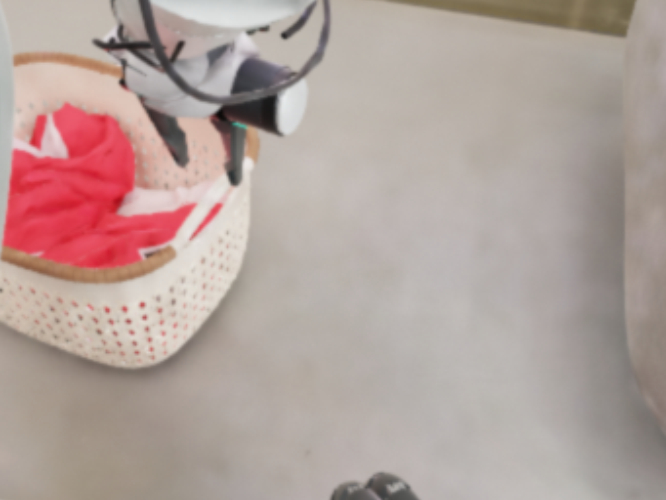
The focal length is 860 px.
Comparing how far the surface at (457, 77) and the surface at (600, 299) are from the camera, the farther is the surface at (457, 77).
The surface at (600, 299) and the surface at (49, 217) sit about 20.3 inches from each other.
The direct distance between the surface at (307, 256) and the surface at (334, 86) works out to 11.3 inches.
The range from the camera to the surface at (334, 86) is 41.2 inches.
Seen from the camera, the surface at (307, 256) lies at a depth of 33.4 inches.
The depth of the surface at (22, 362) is 29.7 inches.
